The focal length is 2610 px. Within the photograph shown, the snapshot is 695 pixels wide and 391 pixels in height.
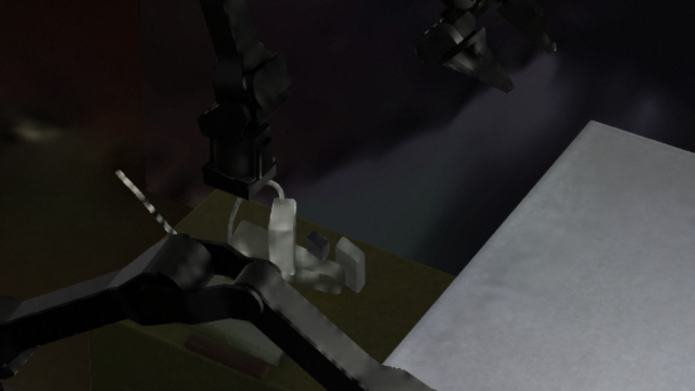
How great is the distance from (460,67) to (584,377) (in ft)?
1.16

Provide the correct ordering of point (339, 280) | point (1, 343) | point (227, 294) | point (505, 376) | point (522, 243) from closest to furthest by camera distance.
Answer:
1. point (227, 294)
2. point (1, 343)
3. point (505, 376)
4. point (522, 243)
5. point (339, 280)

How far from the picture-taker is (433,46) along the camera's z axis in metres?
2.60

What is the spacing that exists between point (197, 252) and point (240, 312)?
0.08m

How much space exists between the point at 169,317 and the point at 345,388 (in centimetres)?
17.2

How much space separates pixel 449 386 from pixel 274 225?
460 millimetres

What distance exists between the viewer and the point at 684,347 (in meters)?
2.76

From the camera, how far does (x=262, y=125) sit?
294.2cm

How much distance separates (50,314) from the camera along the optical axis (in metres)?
2.47

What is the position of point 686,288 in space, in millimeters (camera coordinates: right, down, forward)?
(369, 101, 2840)

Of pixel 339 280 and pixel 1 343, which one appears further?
pixel 339 280

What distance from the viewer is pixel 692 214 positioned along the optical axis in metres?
2.95

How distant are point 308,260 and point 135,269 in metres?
0.76

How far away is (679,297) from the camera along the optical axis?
2827mm

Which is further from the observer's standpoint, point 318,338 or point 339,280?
point 339,280

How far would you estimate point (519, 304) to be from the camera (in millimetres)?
2812

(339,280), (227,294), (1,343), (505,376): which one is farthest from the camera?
(339,280)

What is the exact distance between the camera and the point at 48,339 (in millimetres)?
2494

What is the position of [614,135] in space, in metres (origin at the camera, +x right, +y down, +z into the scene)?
(0.313, -0.071, 3.069)

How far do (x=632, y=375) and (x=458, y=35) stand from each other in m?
0.42

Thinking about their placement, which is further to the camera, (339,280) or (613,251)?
(339,280)

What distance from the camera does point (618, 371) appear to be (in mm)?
2726

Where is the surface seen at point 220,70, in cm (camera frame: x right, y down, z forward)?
(-13.9, -13.8, 287.9)
